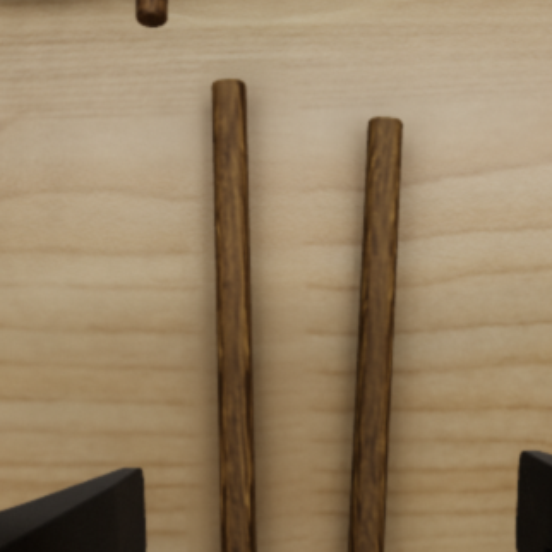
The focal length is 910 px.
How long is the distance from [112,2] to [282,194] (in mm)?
60

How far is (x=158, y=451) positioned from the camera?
7.12 inches

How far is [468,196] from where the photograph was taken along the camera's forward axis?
190 mm

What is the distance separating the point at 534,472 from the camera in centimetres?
11.5

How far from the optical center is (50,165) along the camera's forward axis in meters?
0.20

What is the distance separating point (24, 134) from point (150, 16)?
0.225 ft

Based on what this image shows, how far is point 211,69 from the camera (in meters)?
0.20

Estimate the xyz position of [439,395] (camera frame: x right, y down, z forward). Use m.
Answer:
(0.032, 0.023, 0.181)

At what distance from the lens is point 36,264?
7.49 inches

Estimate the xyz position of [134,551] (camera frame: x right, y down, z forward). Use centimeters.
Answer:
(-1.8, 3.5, 12.3)

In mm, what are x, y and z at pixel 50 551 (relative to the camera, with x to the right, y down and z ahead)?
(-21, 25, 89)

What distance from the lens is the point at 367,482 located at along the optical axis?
0.562 ft

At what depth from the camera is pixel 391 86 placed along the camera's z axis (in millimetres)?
196

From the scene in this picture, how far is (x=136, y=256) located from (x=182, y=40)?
0.165ft

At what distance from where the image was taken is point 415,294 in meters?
0.19

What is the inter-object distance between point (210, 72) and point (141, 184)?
0.03 metres
